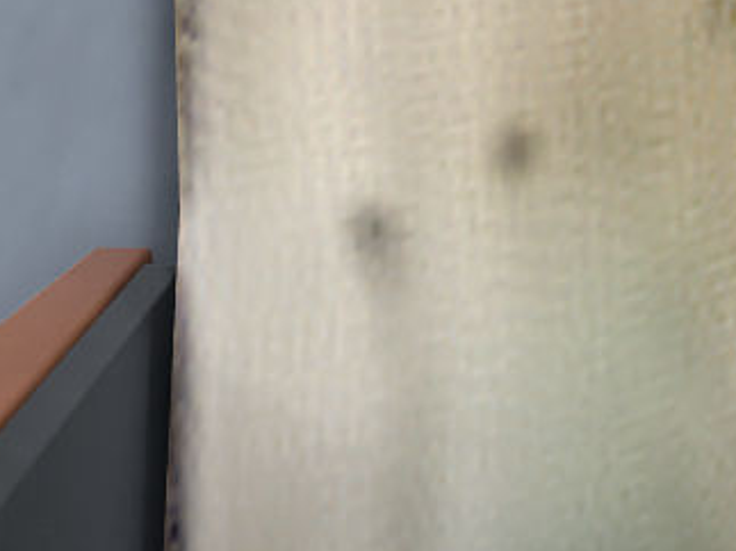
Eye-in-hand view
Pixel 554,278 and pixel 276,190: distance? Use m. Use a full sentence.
The real-world distance between pixel 554,278 and pixel 276,190 is approximately 0.019m.

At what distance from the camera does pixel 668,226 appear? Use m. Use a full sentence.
In camera coordinates, pixel 668,226 has a depth of 0.077m.

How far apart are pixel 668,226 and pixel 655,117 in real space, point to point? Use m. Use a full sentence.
Pixel 668,226 and pixel 655,117 are 0.007m apart.

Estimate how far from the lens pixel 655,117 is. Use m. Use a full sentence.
Pixel 655,117 sits 0.077m from the camera.

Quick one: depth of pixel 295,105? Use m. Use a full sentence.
The depth at pixel 295,105 is 0.079m.

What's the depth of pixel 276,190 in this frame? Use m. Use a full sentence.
The camera sees pixel 276,190 at a depth of 0.079m.

